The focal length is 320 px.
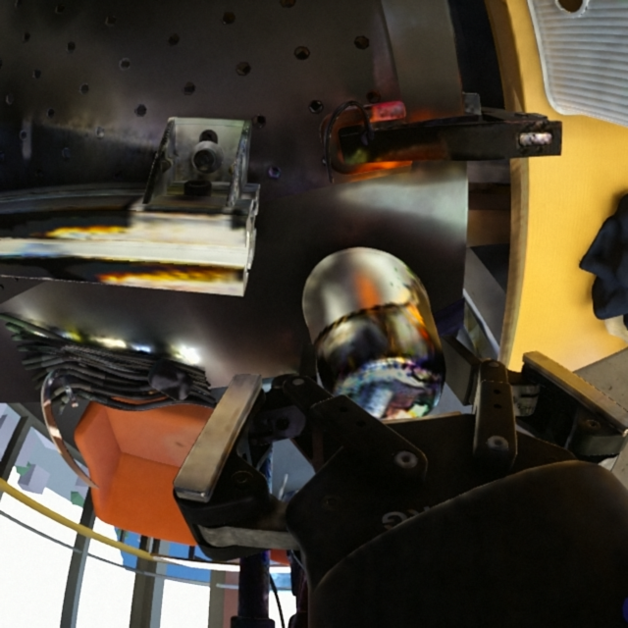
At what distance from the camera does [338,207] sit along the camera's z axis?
163 millimetres

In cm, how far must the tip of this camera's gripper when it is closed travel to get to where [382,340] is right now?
4.5

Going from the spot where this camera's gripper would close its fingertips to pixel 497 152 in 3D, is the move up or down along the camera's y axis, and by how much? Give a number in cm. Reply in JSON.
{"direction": "up", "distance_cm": 8.4}

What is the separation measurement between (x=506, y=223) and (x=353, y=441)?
0.721 m

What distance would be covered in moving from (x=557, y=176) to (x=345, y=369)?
296mm

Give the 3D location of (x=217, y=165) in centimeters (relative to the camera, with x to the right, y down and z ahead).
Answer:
(-4.3, -6.7, 13.1)

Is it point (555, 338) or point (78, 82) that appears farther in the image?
point (555, 338)

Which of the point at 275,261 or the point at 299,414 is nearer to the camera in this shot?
the point at 299,414

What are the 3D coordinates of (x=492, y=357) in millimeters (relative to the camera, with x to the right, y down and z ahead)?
(335, 82, 543)

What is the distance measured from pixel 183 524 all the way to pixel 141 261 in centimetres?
155.1

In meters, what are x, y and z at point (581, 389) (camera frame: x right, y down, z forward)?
(0.095, 0.027, 0.086)

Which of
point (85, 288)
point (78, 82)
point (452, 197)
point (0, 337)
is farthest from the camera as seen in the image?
point (0, 337)

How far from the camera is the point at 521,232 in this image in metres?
0.292

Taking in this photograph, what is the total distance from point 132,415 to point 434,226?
1.206 metres

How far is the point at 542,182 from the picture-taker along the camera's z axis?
242 mm

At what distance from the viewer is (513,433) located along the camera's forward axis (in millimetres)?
73

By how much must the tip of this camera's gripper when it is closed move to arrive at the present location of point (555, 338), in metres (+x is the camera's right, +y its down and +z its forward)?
(0.320, 0.014, 0.210)

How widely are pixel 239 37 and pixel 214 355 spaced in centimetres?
20.2

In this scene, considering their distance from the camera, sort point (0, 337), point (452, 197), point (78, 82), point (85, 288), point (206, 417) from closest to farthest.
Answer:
point (78, 82) → point (452, 197) → point (85, 288) → point (0, 337) → point (206, 417)

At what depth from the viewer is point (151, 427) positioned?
1.076 m

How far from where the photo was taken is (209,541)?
6.8 centimetres

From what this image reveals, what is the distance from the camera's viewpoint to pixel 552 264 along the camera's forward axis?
30.3cm

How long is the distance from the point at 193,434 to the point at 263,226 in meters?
1.134

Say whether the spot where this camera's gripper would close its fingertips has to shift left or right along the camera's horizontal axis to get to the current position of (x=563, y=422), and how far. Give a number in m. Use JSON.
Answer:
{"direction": "right", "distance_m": 0.064}

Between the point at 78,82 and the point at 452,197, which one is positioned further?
the point at 452,197

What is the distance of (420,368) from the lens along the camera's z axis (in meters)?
0.131

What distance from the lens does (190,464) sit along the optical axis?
71 millimetres
